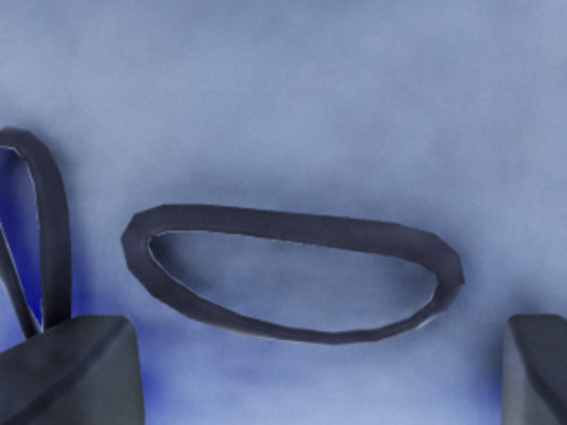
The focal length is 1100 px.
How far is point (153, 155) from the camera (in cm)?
8.1
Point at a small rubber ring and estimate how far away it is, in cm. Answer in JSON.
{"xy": [151, 224], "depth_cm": 8.0}
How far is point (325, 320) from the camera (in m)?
0.09
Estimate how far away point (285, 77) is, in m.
0.08
